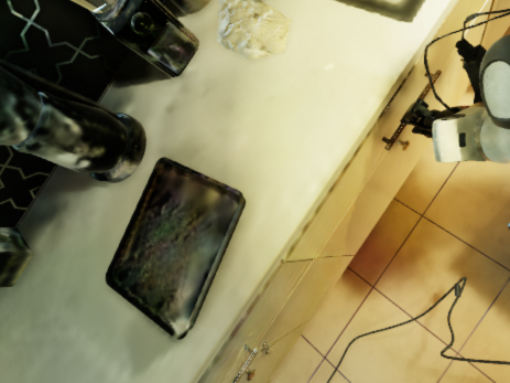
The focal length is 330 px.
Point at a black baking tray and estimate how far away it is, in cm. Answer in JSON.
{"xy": [173, 273], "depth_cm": 64.9}
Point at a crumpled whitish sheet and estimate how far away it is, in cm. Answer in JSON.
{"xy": [264, 29], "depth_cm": 69.5}
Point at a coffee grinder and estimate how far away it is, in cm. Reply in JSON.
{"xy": [112, 8], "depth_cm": 64.5}
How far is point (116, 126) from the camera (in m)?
0.701
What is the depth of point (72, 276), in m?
0.754
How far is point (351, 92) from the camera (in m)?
0.599
